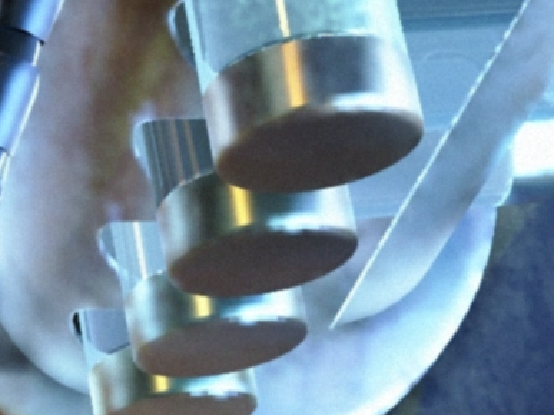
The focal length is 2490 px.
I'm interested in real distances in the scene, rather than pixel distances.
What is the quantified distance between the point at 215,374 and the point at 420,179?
0.07 metres

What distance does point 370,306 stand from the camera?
71.1 cm

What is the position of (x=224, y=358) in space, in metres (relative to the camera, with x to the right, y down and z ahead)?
(-0.013, 0.037, 0.607)

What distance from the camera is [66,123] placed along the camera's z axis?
22.63 inches

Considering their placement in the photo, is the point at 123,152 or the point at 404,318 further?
the point at 404,318

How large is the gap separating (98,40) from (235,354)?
0.343 feet

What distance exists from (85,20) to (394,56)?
3.06 inches

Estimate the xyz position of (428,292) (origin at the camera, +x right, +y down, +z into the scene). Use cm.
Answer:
(4.4, 2.5, 72.7)

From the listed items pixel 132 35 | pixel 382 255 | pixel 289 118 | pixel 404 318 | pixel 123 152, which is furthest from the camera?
pixel 404 318

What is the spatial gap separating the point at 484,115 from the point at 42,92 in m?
0.10

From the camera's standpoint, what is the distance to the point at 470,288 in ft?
2.40

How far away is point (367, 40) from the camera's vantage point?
48.8cm

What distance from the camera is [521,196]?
0.69 m

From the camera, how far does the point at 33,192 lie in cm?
61.9

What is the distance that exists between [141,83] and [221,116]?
0.154 ft

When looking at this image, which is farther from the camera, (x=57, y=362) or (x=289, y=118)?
(x=57, y=362)

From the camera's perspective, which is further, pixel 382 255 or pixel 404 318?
pixel 404 318

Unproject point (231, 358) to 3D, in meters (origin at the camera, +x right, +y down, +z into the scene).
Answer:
(-0.011, 0.037, 0.608)

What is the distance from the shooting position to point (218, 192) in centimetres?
53.3

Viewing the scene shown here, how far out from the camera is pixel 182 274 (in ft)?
1.79

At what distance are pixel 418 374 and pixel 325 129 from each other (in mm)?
239

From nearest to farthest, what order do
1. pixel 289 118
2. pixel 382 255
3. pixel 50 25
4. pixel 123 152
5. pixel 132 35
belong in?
pixel 50 25 < pixel 289 118 < pixel 132 35 < pixel 123 152 < pixel 382 255

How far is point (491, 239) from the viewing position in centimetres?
74.0
